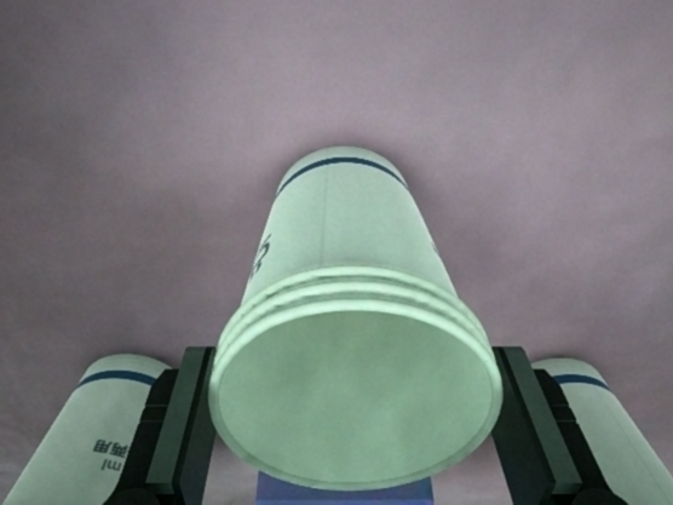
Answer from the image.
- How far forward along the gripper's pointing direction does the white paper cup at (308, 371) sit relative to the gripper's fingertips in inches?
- 0.9 inches more.
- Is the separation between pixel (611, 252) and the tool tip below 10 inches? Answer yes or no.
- yes
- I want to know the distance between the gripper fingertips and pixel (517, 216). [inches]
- Approximately 4.3 inches.
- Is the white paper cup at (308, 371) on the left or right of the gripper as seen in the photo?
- The white paper cup at (308, 371)? left.
